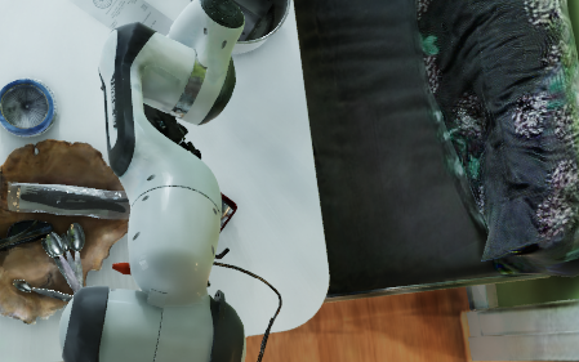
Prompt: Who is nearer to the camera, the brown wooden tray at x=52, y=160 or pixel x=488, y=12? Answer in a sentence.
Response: In the depth comparison of the brown wooden tray at x=52, y=160 and pixel x=488, y=12, the closer one is the brown wooden tray at x=52, y=160.

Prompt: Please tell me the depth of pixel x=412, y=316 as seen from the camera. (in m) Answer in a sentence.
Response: The range from the camera to pixel x=412, y=316 is 2.66 metres.

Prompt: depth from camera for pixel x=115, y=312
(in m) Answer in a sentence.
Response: Seen from the camera, pixel x=115, y=312 lies at a depth of 1.21 metres.

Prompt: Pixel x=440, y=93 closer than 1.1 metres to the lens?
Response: no

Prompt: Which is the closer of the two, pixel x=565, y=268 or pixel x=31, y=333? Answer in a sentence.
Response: Comparing pixel x=565, y=268 and pixel x=31, y=333, the smaller distance from the camera belongs to pixel x=31, y=333.

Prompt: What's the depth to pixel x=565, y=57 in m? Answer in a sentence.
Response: Pixel x=565, y=57 lies at roughly 2.06 metres from the camera.

